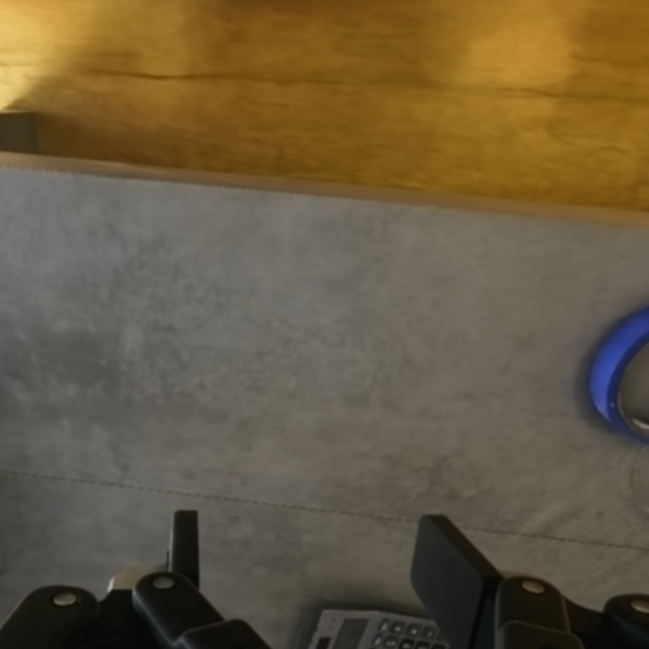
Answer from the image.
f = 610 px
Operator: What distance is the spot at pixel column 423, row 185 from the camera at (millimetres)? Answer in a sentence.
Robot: From the viewpoint of this photo, the spot at pixel column 423, row 185 is 1159 millimetres away.
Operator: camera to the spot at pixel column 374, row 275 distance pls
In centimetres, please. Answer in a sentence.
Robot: Seen from the camera, the spot at pixel column 374, row 275 lies at a depth of 41.9 centimetres.
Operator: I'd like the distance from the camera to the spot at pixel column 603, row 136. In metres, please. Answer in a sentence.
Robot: In this image, the depth of the spot at pixel column 603, row 136 is roughly 1.161 metres.
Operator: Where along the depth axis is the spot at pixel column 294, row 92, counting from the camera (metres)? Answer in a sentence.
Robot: The distance between the lens and the spot at pixel column 294, row 92 is 1.106 metres.
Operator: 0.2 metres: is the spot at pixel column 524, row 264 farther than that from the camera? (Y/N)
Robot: Y
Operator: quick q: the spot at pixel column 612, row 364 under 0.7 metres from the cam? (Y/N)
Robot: Y
